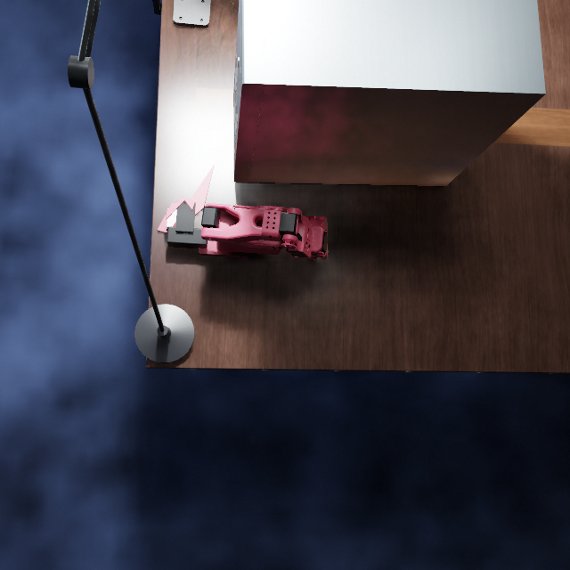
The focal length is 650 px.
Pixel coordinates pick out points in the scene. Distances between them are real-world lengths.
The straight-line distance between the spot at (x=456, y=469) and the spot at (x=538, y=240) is 0.90m.
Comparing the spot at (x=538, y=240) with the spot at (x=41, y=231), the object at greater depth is the spot at (x=41, y=231).
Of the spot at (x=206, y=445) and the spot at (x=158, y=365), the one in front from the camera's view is the spot at (x=158, y=365).
